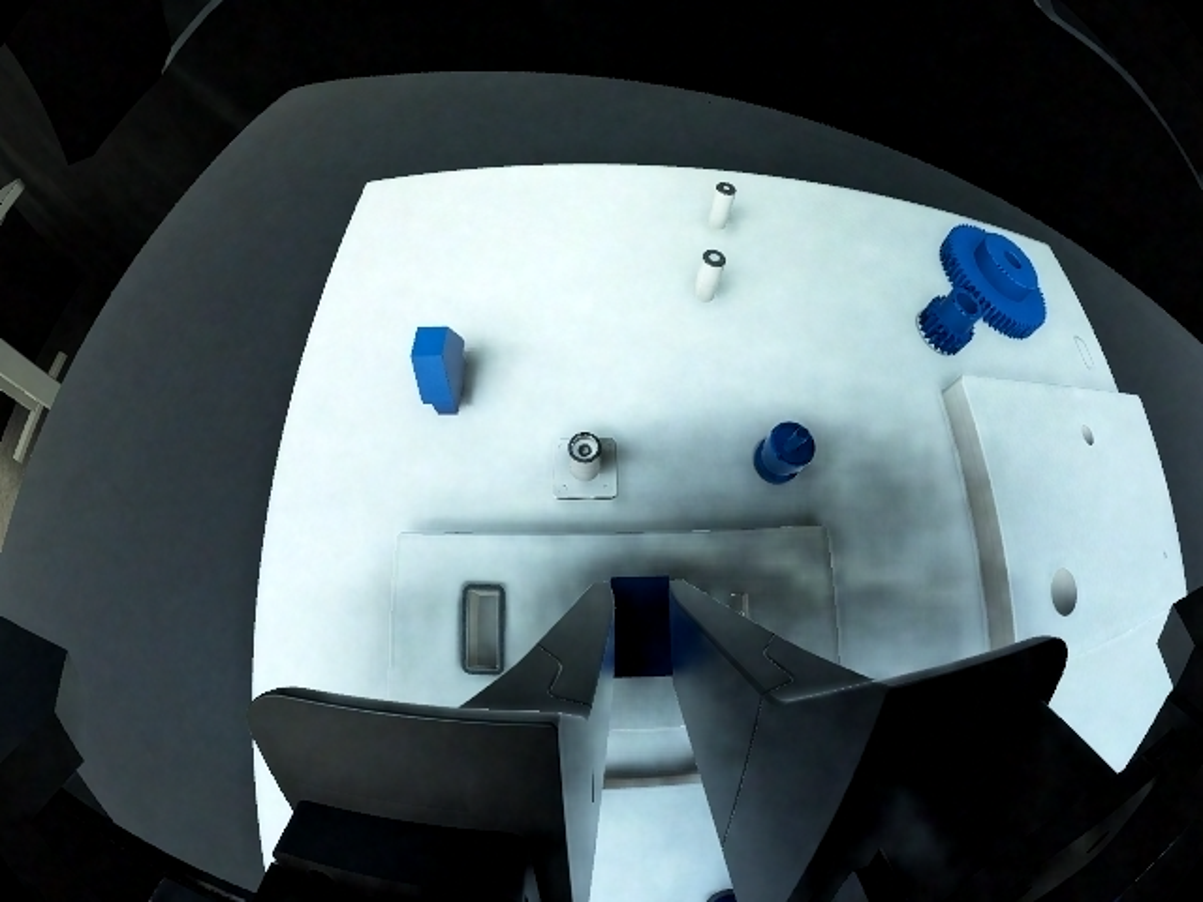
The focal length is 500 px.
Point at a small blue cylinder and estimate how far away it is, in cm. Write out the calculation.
Position in the image: (782, 444)
Edge pixels: (766, 437), (802, 469)
Apparent span = sqrt((802 - 766)^2 + (469 - 437)^2) = 48 px
True span: about 1.3 cm
Depth = focal length * true span / apparent span = 500 * 1.3 / 48 = 13.5 cm
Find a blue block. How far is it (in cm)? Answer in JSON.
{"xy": [643, 630], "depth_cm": 9.6}
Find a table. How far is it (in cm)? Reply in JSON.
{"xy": [46, 391], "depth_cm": 62.3}
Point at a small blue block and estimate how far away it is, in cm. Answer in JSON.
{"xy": [437, 382], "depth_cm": 13.0}
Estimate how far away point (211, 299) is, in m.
0.173
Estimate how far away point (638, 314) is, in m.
0.161
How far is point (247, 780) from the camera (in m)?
0.105
